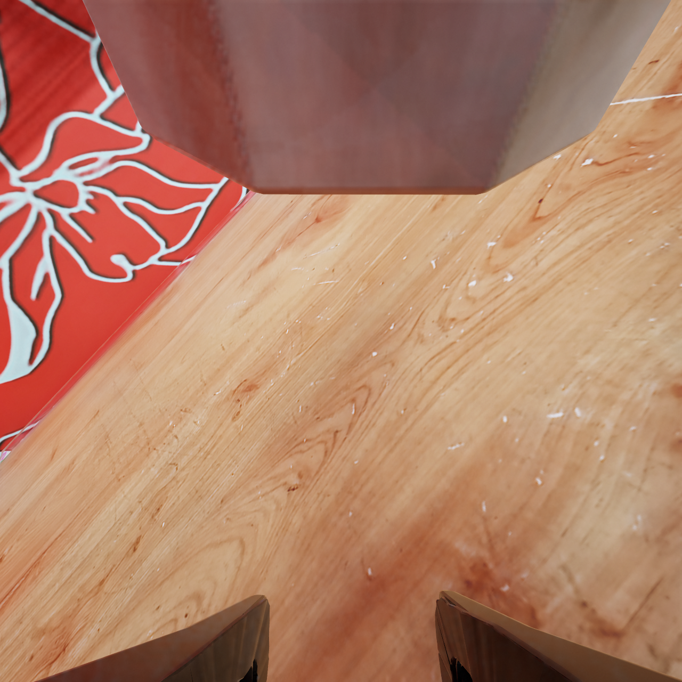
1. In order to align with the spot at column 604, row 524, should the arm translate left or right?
Right, I think.
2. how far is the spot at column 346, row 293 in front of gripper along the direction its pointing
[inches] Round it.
It's 6 inches.
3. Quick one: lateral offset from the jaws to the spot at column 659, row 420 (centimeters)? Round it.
Best guess: 10 centimeters to the right.
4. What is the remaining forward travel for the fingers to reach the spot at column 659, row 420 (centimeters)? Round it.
Around 4 centimeters to go.
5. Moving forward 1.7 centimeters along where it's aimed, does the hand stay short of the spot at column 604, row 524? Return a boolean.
True
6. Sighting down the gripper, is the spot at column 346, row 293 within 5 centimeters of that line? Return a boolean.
False
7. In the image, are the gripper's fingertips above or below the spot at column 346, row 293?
In the image, the gripper's fingertips are below the spot at column 346, row 293.
